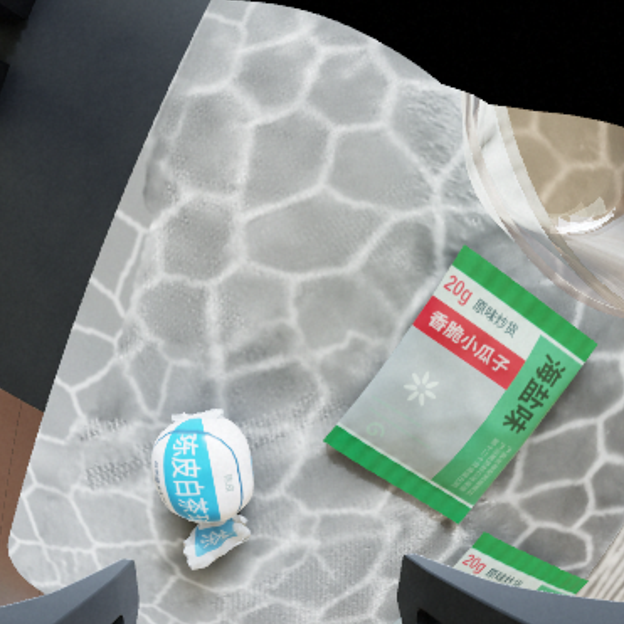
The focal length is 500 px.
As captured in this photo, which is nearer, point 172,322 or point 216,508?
point 216,508

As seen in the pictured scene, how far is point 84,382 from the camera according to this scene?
0.594 ft

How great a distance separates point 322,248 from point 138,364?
0.080m

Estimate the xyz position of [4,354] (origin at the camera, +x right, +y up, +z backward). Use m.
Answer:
(-0.265, -0.045, -0.379)

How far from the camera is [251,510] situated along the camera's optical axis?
18.4 cm

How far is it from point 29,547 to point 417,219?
0.225 metres

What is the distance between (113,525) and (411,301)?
0.498ft

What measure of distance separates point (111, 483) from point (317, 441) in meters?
0.086

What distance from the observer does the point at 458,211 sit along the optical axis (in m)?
0.164

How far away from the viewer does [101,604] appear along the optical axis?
0.075 meters

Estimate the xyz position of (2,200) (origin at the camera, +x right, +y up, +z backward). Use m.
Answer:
(-0.262, 0.088, -0.359)

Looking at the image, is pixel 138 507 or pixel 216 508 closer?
pixel 216 508

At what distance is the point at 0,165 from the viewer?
0.355 meters

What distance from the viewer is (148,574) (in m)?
0.193

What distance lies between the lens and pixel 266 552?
0.187 metres

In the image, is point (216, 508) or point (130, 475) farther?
point (130, 475)

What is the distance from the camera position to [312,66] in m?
0.159
